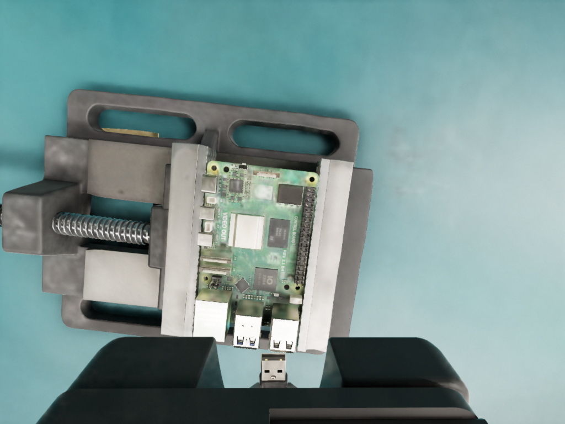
(1) gripper aperture needed for the green circuit board in metres? A rough figure will do.
Solution: 0.06
(2) How much distance separates the camera from the green circuit board in metres? A rough figure will do.
Solution: 0.14
(3) In the real world, how long is the green circuit board in metres? A rough figure will do.
Solution: 0.09
